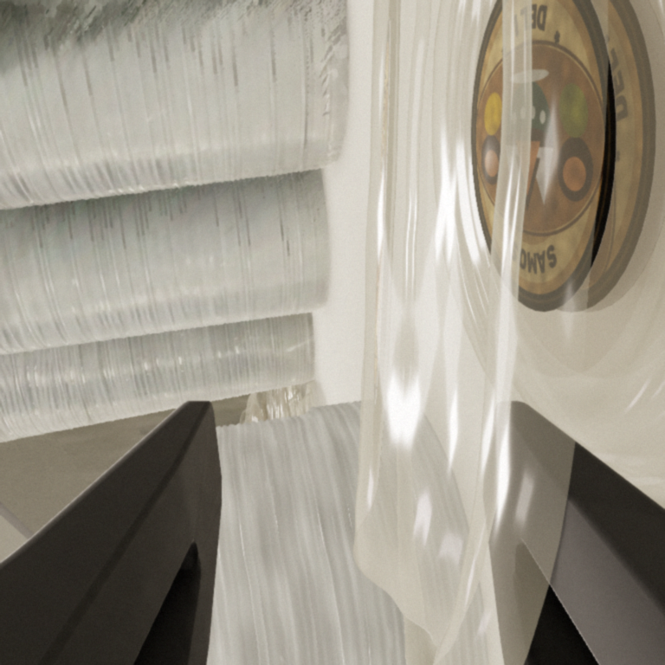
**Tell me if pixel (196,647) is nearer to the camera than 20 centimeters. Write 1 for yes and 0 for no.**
1

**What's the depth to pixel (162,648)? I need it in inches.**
2.6 inches.

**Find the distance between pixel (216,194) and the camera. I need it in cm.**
49.7 centimeters.

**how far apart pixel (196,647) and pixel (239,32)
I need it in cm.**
35.1 centimeters.

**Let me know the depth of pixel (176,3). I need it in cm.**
36.4 centimeters.

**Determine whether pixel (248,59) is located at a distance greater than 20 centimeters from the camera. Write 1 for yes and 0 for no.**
1

